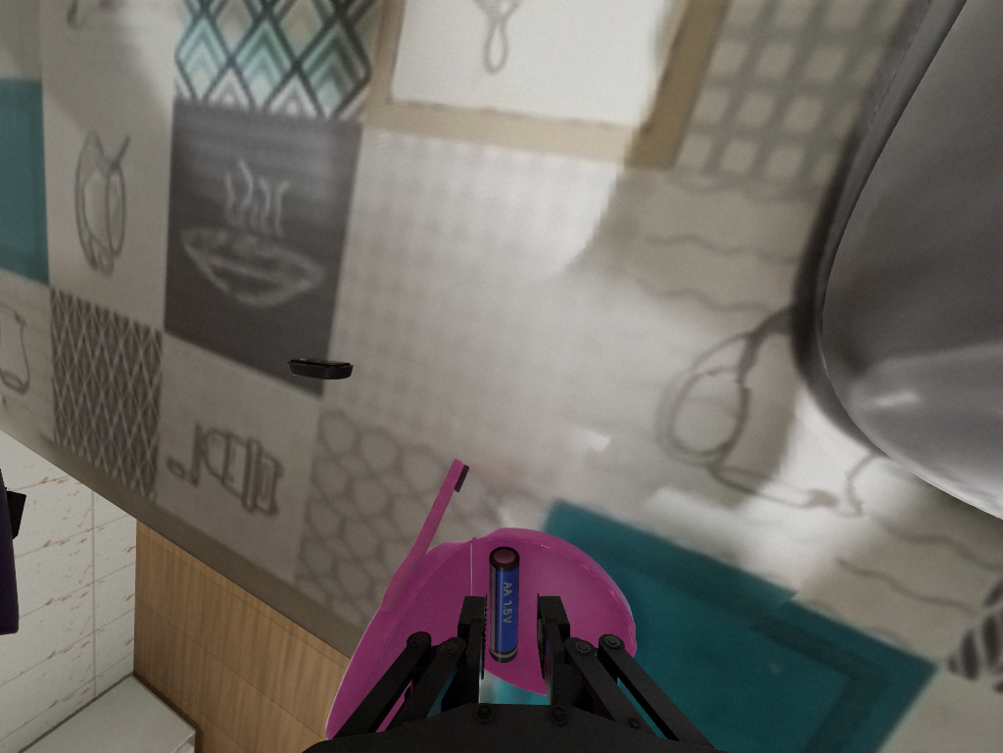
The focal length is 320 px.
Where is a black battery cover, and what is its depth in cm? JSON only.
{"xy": [338, 371], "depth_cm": 15.3}
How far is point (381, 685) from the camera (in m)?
0.083
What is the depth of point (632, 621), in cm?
12.6
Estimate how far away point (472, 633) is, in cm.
10.2
